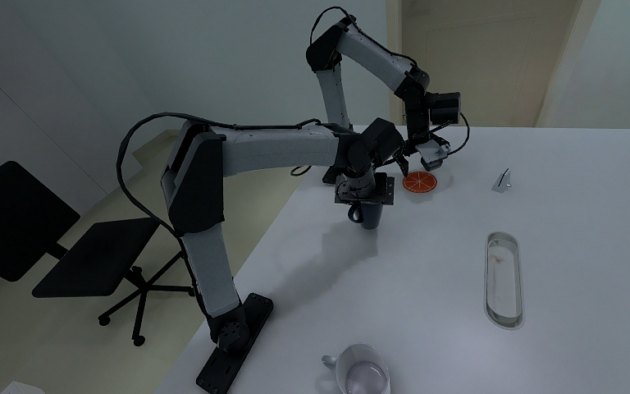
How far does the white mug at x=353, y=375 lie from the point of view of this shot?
0.47m

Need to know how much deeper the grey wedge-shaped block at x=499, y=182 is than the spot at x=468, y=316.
0.19m

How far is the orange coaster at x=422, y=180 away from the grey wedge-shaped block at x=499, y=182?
0.20m

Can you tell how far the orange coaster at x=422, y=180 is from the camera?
0.81m

